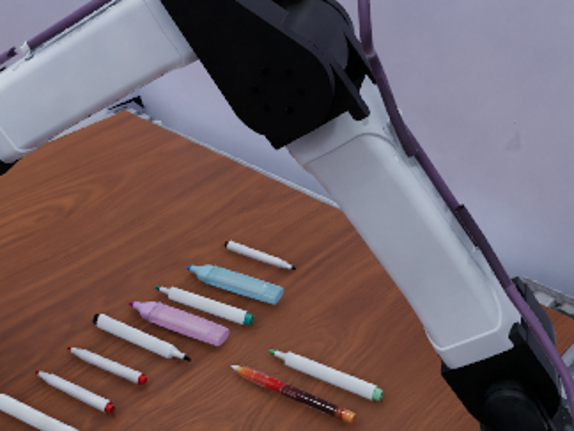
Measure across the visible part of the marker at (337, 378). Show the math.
Actual size ≈ 11.3 cm
Edges: (269, 351), (382, 396)
Size in the image = sqrt((382 - 269)^2 + (396 - 351)^2) = 122 px
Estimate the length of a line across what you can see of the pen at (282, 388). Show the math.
Actual size ≈ 12.2 cm
Edges: (230, 365), (353, 419)
Size in the image = sqrt((353 - 230)^2 + (419 - 365)^2) = 134 px
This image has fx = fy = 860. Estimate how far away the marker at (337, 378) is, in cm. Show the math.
Distance from the camera = focal length * actual size / size in the image = 860 * 11.3 / 122 = 79.7 cm
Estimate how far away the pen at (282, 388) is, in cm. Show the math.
Distance from the camera = focal length * actual size / size in the image = 860 * 12.2 / 134 = 78.3 cm
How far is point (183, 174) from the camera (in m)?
1.090
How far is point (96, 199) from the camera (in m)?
1.038
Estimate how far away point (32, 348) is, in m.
0.807
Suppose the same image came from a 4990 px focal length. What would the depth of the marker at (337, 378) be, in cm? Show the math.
Distance from the camera = focal length * actual size / size in the image = 4990 * 11.3 / 122 = 462.2 cm
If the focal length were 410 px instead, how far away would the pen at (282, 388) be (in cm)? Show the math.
Distance from the camera = focal length * actual size / size in the image = 410 * 12.2 / 134 = 37.3 cm
